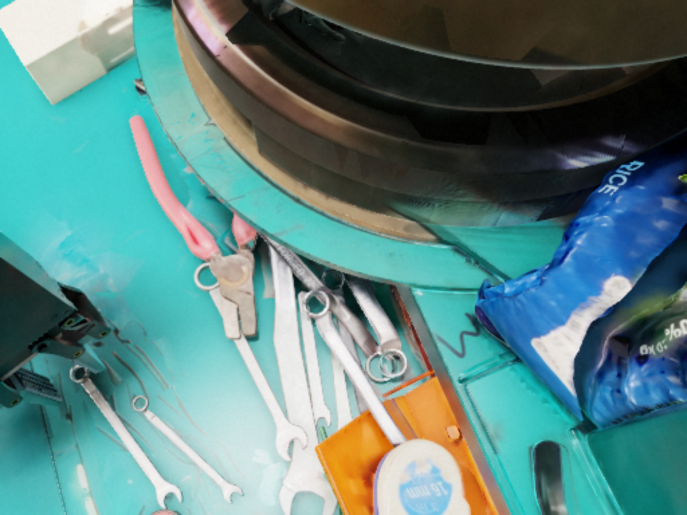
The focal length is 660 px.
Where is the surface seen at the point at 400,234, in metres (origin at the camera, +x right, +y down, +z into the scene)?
(0.036, -0.015, 0.412)

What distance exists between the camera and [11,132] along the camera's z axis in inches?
23.59

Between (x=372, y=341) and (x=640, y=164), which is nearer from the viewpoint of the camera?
(x=640, y=164)

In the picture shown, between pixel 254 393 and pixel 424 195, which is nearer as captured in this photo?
pixel 424 195

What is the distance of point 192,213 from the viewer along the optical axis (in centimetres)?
57.3

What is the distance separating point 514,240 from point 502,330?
6.7cm

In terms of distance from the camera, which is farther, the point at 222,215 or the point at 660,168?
the point at 222,215

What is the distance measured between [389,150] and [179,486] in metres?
0.311

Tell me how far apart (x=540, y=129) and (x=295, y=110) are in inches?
5.11

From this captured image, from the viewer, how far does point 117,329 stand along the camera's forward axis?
0.537 m

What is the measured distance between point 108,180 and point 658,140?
44.3cm

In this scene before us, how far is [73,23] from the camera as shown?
0.567m

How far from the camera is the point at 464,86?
371 mm

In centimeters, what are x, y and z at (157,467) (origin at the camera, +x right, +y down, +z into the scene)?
(-14.2, 16.0, 50.0)

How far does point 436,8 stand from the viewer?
23.0 cm

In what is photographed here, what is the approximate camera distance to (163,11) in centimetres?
48.2

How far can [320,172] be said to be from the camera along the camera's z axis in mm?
395

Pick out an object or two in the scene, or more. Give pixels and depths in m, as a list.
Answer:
- large ring spanner [364, 335]: 0.519 m
- silver open end spanner [286, 337]: 0.528 m
- flat spanner [318, 411]: 0.511 m
- pink handled pliers [243, 295]: 0.529 m
